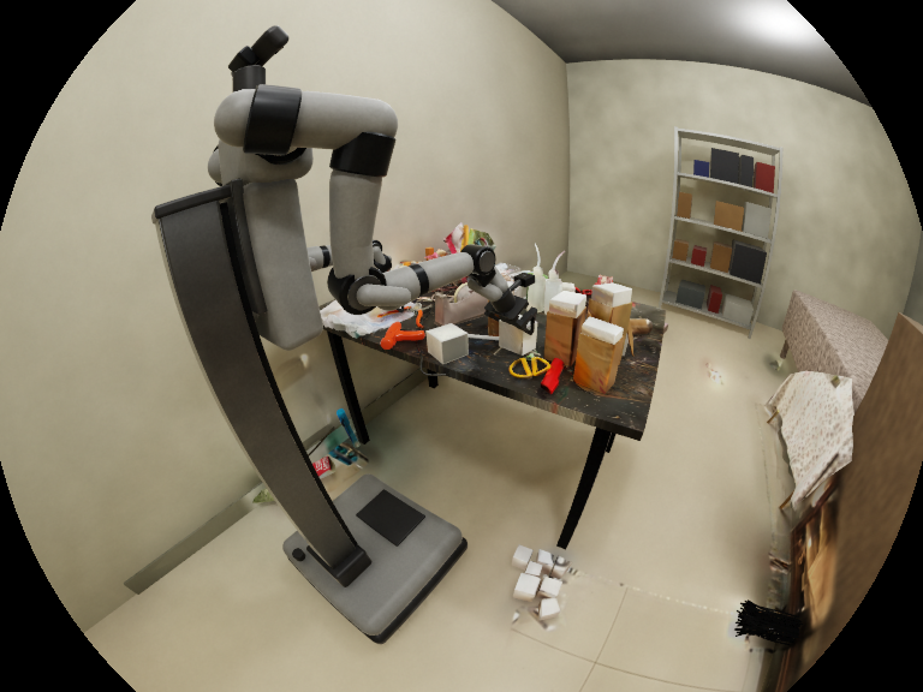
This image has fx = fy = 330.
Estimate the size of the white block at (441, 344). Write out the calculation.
Physical size ≈ 11.6 cm
Endpoints: (427, 349), (467, 337)
Size in pixels = √((467 - 427)² + (349 - 337)²) = 42 px
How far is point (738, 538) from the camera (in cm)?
84.4
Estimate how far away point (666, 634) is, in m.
0.622
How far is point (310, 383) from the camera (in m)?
1.354
